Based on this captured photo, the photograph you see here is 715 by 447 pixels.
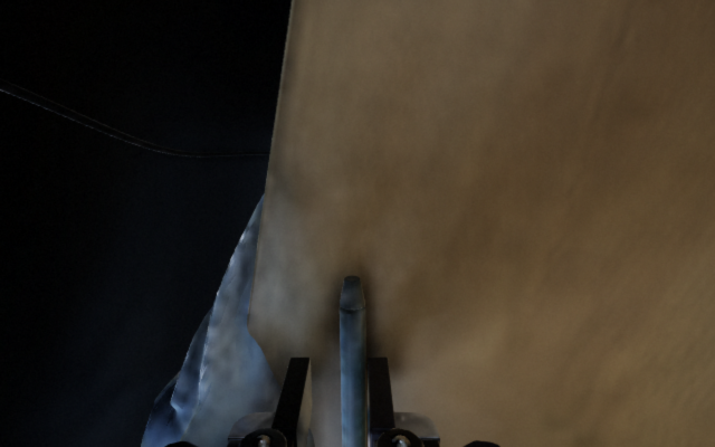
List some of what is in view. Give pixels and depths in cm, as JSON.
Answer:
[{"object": "pen", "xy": [354, 319], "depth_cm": 14.3}]

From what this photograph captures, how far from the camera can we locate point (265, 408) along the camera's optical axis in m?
0.153

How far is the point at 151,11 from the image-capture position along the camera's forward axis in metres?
0.114

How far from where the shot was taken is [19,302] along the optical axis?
10.2cm

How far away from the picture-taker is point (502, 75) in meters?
0.132

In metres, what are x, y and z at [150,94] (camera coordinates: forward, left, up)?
(0.125, 0.062, 0.039)

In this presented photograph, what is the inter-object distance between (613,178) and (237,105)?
14.8 centimetres

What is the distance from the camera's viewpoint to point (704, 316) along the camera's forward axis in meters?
0.151

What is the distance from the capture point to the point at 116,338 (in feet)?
0.482

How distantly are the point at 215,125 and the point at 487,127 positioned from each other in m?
0.107

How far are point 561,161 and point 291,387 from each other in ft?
0.374

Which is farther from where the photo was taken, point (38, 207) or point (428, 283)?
point (428, 283)

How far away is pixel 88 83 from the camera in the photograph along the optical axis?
0.101 metres

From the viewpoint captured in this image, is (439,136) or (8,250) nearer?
(8,250)

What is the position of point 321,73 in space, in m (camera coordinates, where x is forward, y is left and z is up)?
(0.132, 0.012, 0.048)

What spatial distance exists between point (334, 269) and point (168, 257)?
7.1cm

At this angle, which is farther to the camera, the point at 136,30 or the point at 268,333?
the point at 268,333

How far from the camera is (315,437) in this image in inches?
6.57
